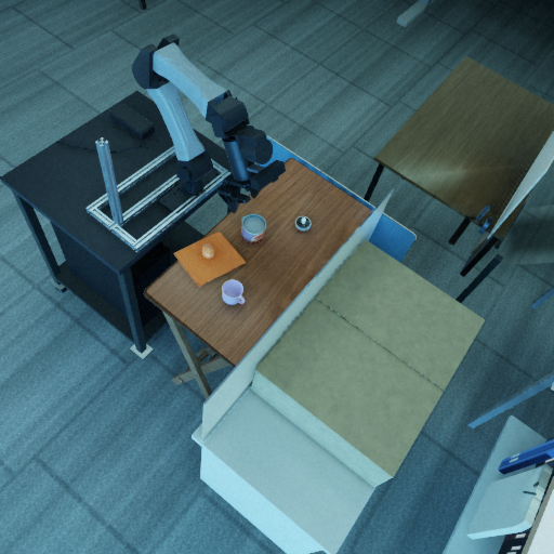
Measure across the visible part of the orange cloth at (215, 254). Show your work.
Real span ≈ 14.3 cm
Endpoints: (185, 270), (232, 246)
Span in the image = √((232 - 185)² + (270 - 246)²) = 53 px
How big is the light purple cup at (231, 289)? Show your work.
Real span ≈ 6.2 cm
Endpoints: (231, 279), (233, 303)
Span in the image = √((233 - 231)² + (303 - 279)²) = 24 px
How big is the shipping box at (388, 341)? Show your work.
Real span ≈ 51.5 cm
Endpoints: (312, 438), (434, 285)
Span in the image = √((434 - 312)² + (438 - 285)²) = 196 px
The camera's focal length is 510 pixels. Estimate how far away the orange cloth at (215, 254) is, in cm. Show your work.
Depth = focal length · real span / span in the image = 510 · 14.3 / 53 = 137.6 cm
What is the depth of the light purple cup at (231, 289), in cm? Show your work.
Depth = focal length · real span / span in the image = 510 · 6.2 / 24 = 131.8 cm
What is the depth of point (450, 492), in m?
1.80
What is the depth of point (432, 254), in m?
2.34
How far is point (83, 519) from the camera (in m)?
1.60
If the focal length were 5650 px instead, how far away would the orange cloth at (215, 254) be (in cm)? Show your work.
Depth = focal length · real span / span in the image = 5650 · 14.3 / 53 = 1524.4 cm
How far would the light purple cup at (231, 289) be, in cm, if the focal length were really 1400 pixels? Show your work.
Depth = focal length · real span / span in the image = 1400 · 6.2 / 24 = 361.7 cm
